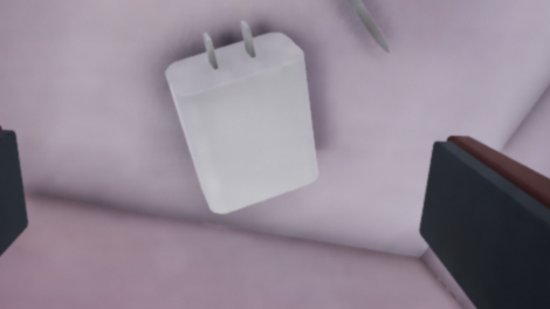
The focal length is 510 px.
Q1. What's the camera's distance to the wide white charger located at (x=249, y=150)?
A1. About 0.173 m.

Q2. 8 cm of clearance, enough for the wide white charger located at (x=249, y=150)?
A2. Yes.

